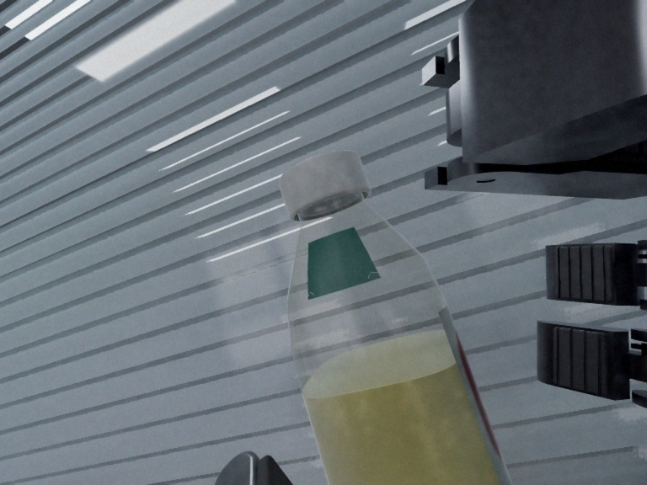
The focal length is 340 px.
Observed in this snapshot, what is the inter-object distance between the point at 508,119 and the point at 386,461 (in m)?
0.101

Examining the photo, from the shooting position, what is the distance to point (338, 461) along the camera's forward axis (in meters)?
0.109

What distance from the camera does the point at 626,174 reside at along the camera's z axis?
58 millimetres

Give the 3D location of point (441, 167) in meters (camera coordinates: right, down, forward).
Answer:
(0.022, -0.014, 0.064)

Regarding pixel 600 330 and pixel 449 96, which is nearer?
pixel 449 96

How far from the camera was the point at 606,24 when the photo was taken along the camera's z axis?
0.035 metres

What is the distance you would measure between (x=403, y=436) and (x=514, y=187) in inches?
3.08

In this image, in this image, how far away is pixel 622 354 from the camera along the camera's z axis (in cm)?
12.1

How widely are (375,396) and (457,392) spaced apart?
24mm

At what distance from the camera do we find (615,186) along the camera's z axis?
0.068 m

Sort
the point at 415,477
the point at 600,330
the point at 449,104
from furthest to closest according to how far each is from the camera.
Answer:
the point at 600,330, the point at 415,477, the point at 449,104

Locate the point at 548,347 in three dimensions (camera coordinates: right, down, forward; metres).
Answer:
(0.085, 0.039, 0.133)

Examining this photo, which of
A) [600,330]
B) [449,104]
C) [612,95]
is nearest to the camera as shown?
[612,95]

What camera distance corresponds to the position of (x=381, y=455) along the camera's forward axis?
10.4 centimetres

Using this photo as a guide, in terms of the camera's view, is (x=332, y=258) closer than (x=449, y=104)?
No

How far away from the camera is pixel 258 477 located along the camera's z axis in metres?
0.083

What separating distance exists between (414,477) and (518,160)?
0.312ft

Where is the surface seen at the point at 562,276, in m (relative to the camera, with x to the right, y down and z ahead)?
(0.095, 0.014, 0.140)

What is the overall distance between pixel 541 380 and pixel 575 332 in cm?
2.3

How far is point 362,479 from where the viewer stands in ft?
0.348

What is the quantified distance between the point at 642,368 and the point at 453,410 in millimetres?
70

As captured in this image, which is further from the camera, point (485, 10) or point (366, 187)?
point (366, 187)

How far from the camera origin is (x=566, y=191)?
0.236 feet
